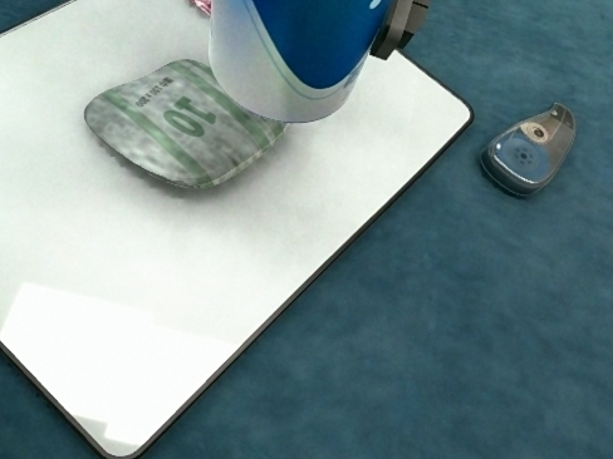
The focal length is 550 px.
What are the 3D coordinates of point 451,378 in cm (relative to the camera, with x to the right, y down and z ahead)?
(7.4, 7.6, 28.4)

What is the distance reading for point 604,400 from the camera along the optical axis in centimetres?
29.9

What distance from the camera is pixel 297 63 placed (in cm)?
19.5

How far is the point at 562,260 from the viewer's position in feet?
1.101

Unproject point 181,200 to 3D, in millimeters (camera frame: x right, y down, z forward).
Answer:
(-66, -16, 290)

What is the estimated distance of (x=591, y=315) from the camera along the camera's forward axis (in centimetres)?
32.2

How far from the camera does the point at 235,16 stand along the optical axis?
0.617 ft

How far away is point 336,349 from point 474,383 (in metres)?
0.075

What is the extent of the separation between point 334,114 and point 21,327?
0.210 m

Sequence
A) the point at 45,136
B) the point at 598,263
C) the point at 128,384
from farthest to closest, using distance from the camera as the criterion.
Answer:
the point at 598,263
the point at 45,136
the point at 128,384

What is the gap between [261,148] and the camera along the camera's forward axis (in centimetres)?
30.5

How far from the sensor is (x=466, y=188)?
344 millimetres

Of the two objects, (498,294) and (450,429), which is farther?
(498,294)

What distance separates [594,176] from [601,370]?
0.135 m

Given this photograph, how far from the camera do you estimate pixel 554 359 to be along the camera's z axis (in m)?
0.303

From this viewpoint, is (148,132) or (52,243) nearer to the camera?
(52,243)

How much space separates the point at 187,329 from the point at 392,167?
156 millimetres

